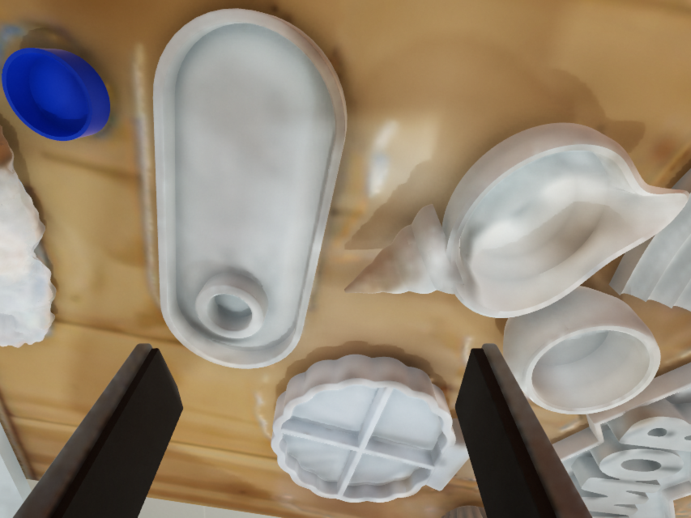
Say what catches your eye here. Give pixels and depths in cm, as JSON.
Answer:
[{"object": "white scalloped dish", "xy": [410, 426], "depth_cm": 20.6}, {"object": "white oval candle tray", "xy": [280, 145], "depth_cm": 13.7}, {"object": "white word letters", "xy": [634, 473], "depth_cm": 20.6}, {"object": "blue bottle cap", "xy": [42, 83], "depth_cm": 13.2}, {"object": "white conch dish", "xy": [501, 224], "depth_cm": 14.7}]

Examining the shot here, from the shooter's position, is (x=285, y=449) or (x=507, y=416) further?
(x=285, y=449)

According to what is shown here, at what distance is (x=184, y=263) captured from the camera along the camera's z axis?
165 mm

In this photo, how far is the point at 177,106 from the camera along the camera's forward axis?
13.2 centimetres

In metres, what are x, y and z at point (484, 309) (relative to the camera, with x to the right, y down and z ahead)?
(0.052, 0.019, 0.132)

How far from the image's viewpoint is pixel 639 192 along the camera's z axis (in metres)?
0.113

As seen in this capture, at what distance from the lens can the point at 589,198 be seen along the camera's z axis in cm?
13.6

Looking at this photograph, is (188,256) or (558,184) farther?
(188,256)

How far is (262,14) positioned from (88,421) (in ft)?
0.397

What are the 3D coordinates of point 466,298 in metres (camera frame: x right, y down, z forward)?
(0.044, 0.014, 0.130)

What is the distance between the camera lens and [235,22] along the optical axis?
0.112 metres

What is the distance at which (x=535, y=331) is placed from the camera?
14.6 centimetres

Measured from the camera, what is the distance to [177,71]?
0.125 metres

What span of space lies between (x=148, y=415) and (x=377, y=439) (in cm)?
15.5

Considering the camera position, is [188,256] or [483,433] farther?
[188,256]

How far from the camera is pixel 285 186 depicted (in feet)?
0.475

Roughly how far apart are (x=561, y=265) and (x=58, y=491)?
166 millimetres

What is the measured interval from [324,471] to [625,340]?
187mm
